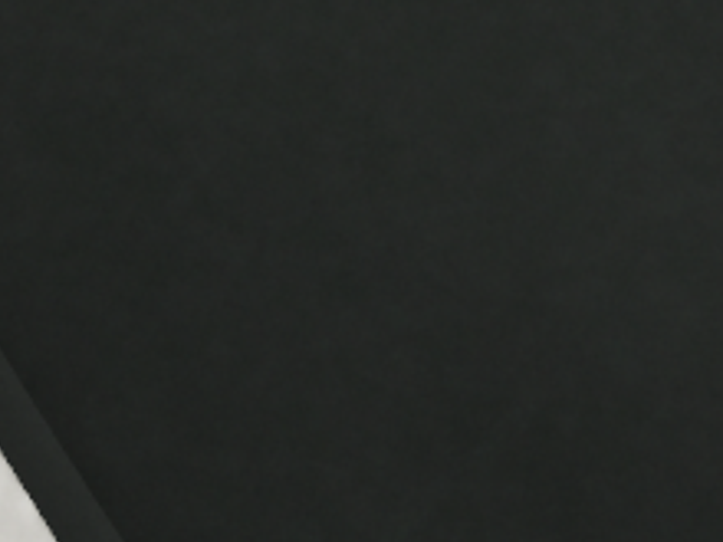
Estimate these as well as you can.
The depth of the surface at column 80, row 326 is nineteen centimetres.
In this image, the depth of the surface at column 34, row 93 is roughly twenty centimetres.
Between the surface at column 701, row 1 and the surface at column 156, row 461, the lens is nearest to the surface at column 156, row 461.
